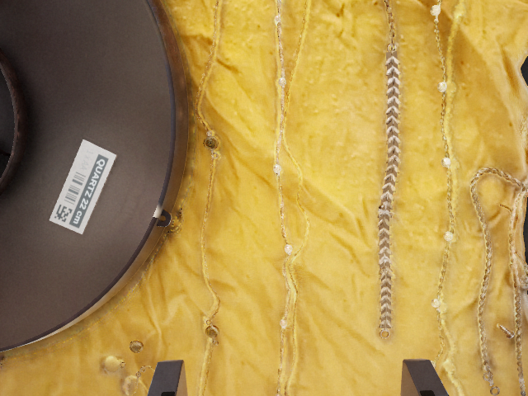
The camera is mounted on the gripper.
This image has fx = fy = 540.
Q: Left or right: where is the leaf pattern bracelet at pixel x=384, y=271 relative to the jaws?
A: right
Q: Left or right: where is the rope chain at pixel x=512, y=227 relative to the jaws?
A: right
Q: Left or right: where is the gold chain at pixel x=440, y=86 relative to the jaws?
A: right
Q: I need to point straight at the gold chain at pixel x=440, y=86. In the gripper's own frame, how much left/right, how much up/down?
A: right: 0.066 m, up: 0.082 m
